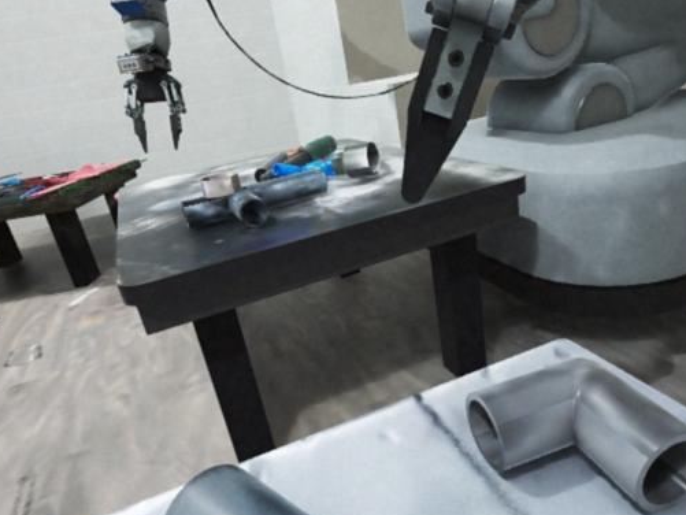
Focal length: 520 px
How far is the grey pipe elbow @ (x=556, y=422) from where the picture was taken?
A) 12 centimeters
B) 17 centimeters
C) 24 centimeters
B)

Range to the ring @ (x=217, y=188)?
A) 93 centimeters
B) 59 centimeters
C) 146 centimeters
B)

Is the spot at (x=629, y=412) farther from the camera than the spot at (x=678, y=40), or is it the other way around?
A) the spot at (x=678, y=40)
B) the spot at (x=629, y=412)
A)

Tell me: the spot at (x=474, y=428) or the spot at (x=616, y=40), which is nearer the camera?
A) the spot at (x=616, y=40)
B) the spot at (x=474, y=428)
B)

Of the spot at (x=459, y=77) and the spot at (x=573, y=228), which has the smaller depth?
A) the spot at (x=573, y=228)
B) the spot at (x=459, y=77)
B)

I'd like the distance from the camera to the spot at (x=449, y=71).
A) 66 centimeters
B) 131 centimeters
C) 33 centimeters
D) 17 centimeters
D)

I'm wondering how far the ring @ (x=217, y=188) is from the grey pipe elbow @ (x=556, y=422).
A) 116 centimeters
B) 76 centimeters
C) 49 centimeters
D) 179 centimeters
C)

